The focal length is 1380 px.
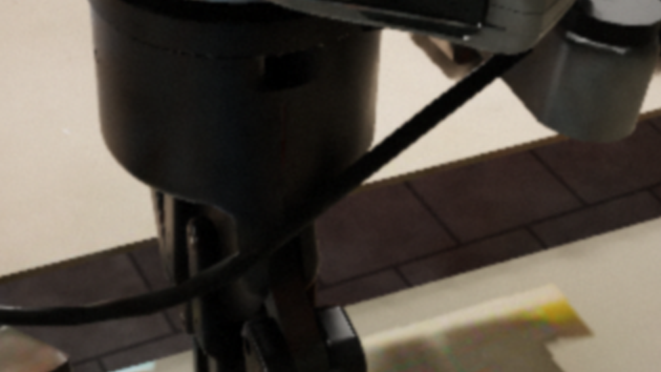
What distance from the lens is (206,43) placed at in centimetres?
31.9

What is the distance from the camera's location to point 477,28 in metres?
0.29

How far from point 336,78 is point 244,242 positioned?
0.165 ft

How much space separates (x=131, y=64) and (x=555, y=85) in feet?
0.34

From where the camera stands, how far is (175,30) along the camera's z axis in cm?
31.9

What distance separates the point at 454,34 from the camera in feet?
0.97

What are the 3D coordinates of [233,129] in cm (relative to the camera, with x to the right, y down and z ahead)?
(-2.3, -1.4, 33.5)

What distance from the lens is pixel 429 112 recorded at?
0.35m

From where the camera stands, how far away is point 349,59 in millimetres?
338

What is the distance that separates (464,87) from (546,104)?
0.80 inches

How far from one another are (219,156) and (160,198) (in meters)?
0.11

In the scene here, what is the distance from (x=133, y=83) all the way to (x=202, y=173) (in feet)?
0.09

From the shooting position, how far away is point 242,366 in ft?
1.48

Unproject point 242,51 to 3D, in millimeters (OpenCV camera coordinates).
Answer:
(-20, -31, 320)

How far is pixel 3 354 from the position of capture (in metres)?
0.48

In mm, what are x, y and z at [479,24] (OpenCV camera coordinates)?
(31, -34, 292)

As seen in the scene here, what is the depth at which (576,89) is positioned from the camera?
13.21 inches
